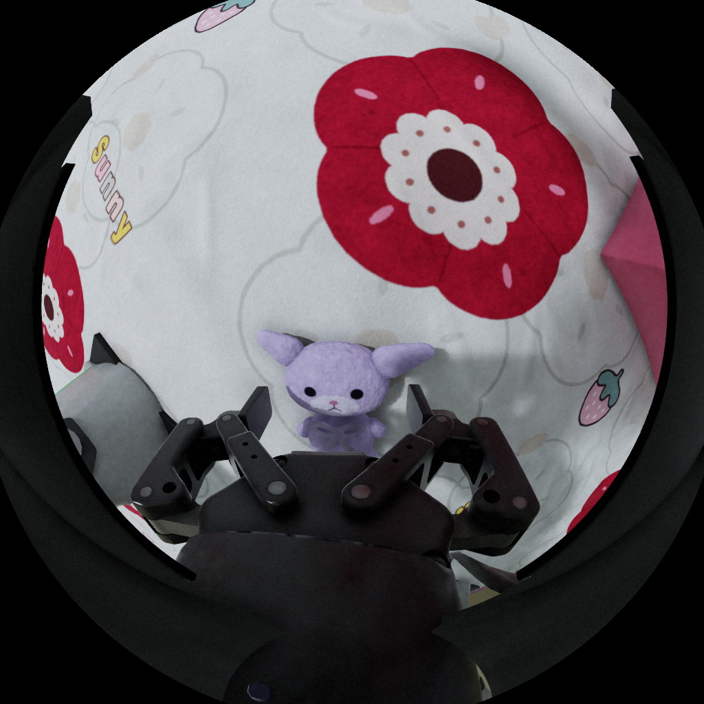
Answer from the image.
Ranking the purple plush toy near (315,381) and pixel (318,518) by distance from the camera, which comes out farther?
Answer: purple plush toy near (315,381)
What is the depth value of pixel (245,611) (centimeters)?
Answer: 0.9
Please tell me the depth of pixel (447,441) as seen from the camera. In centimeters, please.
Answer: 10.4
How far off is pixel (467,447) from whoever took this picture (centimeters)?
Answer: 10.2
How far is pixel (326,355) from where the picture was taken (centimeters)?
Answer: 15.4
camera to pixel (356,475) distance pls
In centimeters, please.
Answer: 8.3
How far back from the lens is pixel (98,427) (centimeters)?
Answer: 14.0
